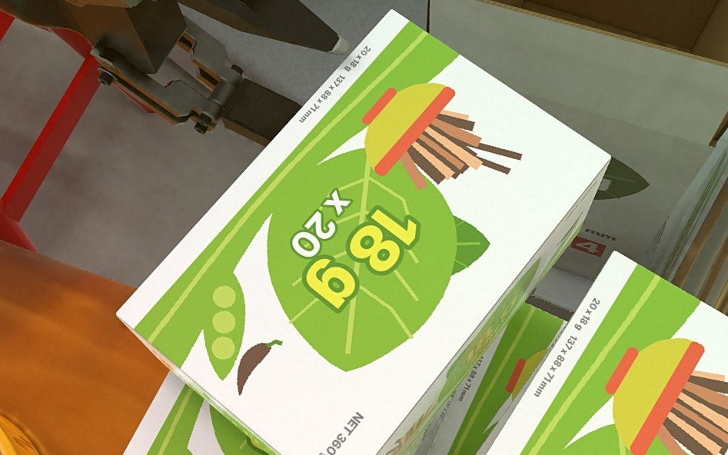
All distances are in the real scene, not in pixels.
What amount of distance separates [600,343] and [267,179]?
0.117 m

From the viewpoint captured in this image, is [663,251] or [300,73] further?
[663,251]

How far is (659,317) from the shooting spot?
0.324m

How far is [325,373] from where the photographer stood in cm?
32.4

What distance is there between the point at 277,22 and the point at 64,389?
1.618ft

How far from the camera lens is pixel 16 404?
766 mm

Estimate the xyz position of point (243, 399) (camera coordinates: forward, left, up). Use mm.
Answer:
(322, 36, -52)

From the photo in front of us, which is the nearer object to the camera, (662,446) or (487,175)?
(662,446)

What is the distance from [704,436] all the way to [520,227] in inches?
3.21

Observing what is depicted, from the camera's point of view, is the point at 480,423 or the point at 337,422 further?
the point at 480,423

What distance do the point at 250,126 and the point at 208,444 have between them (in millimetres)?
132

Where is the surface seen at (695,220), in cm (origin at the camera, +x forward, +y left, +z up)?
(112.3, -34.6, 0.8)

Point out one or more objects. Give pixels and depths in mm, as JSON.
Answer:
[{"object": "white green product box", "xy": [293, 293], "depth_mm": 332}]

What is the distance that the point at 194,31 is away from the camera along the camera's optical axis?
0.446m

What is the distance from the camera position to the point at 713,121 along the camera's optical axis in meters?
0.714

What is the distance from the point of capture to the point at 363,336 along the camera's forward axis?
0.327 m

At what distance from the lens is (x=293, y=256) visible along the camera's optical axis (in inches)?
13.21

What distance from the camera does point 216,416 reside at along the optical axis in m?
0.393
